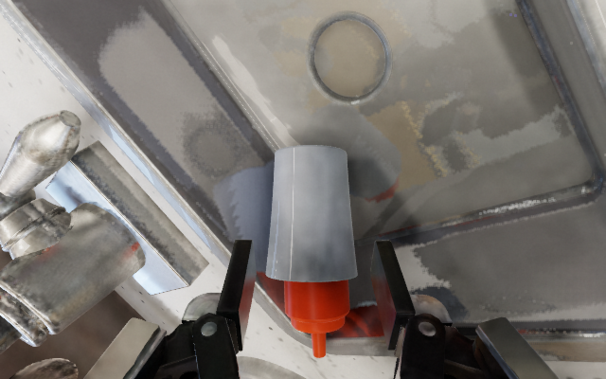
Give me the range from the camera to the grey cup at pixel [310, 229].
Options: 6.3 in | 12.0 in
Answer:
6.3 in
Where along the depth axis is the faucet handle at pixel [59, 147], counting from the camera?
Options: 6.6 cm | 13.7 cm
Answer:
13.7 cm
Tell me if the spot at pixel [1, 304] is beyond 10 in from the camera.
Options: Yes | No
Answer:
No
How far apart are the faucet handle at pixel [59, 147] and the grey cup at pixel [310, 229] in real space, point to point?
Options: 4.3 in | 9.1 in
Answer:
4.3 in
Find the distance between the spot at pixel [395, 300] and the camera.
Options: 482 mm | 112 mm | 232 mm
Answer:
112 mm
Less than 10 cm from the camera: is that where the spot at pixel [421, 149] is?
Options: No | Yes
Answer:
No
